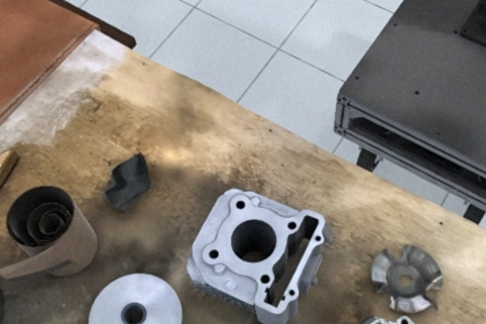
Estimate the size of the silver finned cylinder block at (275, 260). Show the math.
Physical span ≈ 14.3 cm
Edge pixels: (204, 223), (317, 282)
Span in the image = sqrt((317 - 204)^2 + (282 - 223)^2) = 127 px
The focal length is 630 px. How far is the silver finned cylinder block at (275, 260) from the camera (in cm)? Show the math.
Distance = focal length * physical span / span in the image = 630 * 14.3 / 127 = 70.9 cm
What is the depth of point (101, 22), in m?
1.606
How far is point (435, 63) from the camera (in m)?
1.551
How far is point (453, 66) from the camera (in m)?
1.545
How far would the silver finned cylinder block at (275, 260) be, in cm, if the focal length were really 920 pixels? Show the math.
Distance = focal length * physical span / span in the image = 920 * 14.3 / 127 = 103.6 cm
